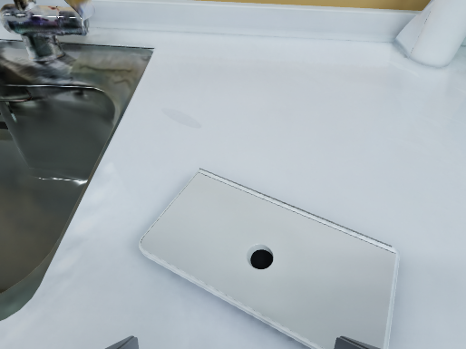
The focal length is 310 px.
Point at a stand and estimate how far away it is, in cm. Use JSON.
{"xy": [224, 254], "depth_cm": 23.1}
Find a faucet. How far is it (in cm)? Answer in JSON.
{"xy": [59, 19], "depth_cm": 48.6}
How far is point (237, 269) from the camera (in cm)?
22.2
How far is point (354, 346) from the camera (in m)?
0.10
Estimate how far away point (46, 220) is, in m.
0.53
